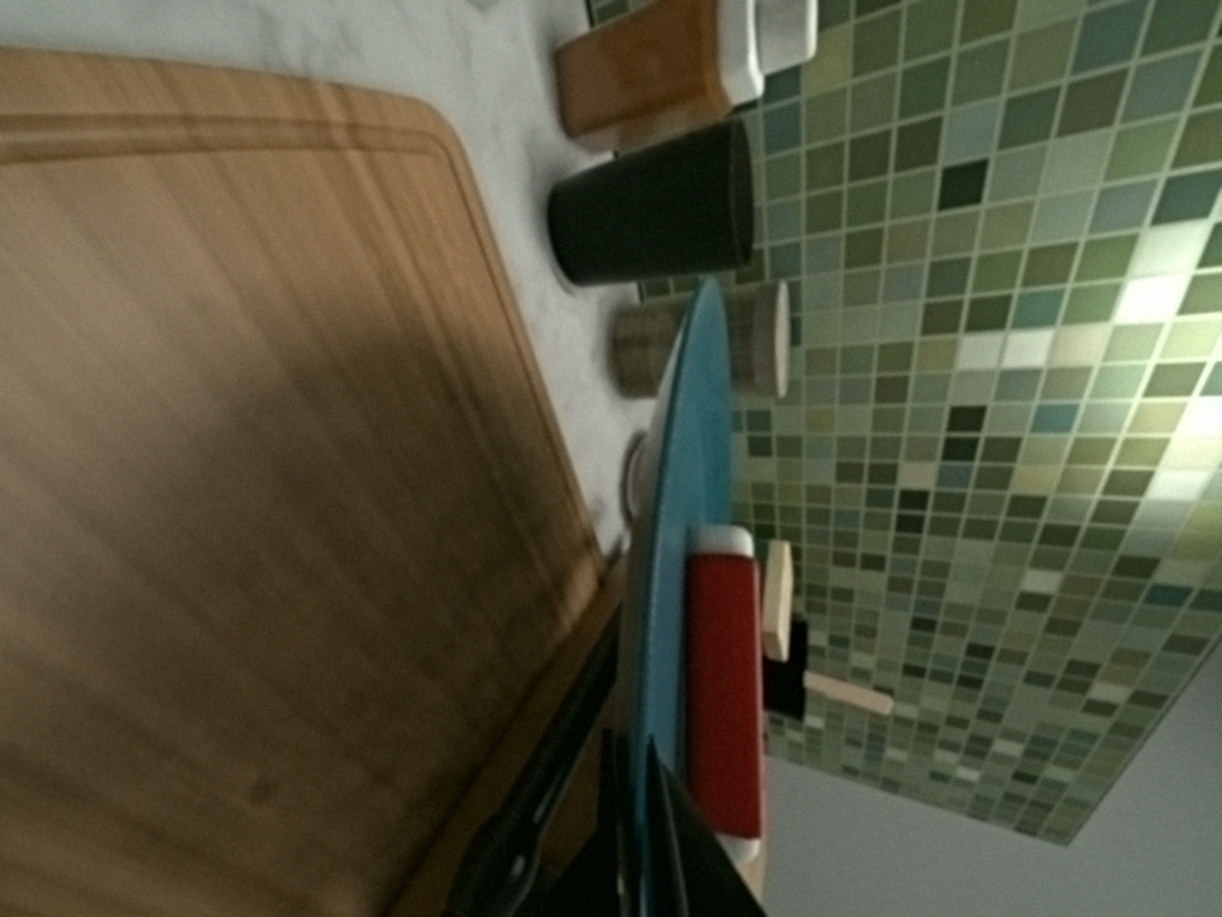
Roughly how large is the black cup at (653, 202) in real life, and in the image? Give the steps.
Actual span ≈ 15.8 cm
Endpoints: (546, 214), (753, 191)
Span in the image = √((753 − 546)² + (214 − 191)²) = 208 px
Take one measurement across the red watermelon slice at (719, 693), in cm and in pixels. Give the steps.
Actual span ≈ 3.1 cm
Endpoints: (683, 693), (760, 693)
Span in the image = 760 − 683 = 77 px
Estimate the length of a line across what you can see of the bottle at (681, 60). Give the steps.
Actual span ≈ 14.1 cm
Endpoints: (557, 99), (754, 38)
Span in the image = √((754 − 557)² + (99 − 38)²) = 206 px
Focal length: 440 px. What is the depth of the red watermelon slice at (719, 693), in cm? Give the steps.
Distance = focal length × actual span ÷ span in the image = 440 × 3.1 ÷ 77 = 17.7 cm
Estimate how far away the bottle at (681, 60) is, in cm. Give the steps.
Distance = focal length × actual span ÷ span in the image = 440 × 14.1 ÷ 206 = 30.1 cm
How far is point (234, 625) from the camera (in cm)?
14.8
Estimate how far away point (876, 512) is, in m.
0.521
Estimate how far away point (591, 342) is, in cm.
39.3
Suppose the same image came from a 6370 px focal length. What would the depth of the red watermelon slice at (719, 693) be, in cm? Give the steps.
Distance = focal length × actual span ÷ span in the image = 6370 × 3.1 ÷ 77 = 256.5 cm
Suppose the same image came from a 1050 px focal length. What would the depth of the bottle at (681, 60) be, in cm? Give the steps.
Distance = focal length × actual span ÷ span in the image = 1050 × 14.1 ÷ 206 = 71.9 cm
